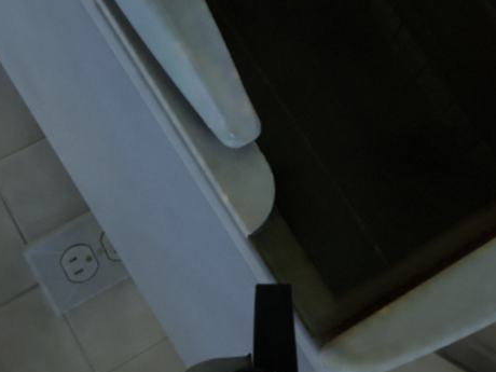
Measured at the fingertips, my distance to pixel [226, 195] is 103mm.
